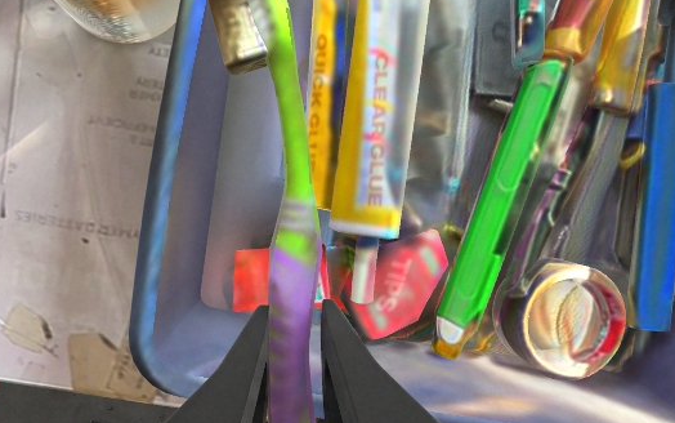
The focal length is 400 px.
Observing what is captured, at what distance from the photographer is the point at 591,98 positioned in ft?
0.691

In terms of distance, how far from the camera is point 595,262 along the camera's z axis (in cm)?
22.1

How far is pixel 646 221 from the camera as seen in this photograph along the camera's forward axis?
0.669 feet

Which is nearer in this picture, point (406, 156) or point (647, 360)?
point (406, 156)

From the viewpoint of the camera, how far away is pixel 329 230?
20.4cm

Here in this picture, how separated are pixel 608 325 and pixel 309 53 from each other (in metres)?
0.192

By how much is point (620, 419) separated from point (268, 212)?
0.177m

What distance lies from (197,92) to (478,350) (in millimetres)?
186

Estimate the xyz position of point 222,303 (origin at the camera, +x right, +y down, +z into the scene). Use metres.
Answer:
(-0.060, 0.047, 0.200)

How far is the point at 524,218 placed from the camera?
21.6 centimetres

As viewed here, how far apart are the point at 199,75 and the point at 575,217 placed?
194 mm

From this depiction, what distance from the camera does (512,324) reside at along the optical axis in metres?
0.202

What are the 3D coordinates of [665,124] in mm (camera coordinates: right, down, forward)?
(148, -40, 201)

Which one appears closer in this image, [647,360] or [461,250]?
[461,250]

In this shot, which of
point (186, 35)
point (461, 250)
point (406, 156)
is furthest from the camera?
point (461, 250)

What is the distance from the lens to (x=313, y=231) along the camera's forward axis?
0.107m

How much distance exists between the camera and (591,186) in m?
0.219
